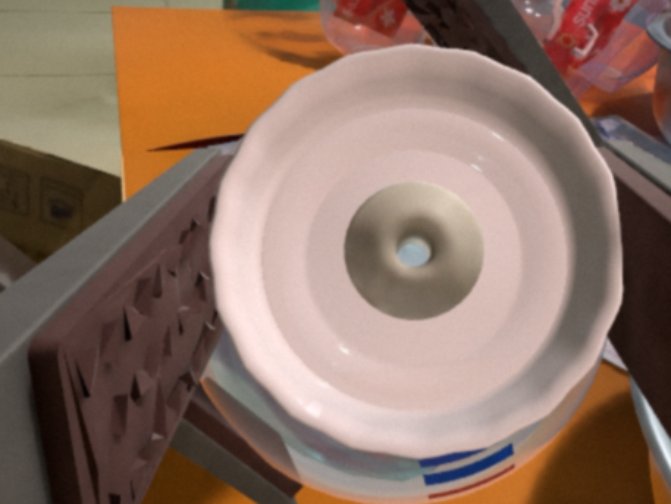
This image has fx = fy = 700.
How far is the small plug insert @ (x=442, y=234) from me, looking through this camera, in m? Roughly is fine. 0.08 metres
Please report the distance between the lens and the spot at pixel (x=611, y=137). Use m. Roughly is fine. 0.50 metres
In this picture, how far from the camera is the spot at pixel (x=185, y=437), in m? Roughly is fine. 0.11 metres
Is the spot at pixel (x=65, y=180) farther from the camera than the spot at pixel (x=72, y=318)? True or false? true
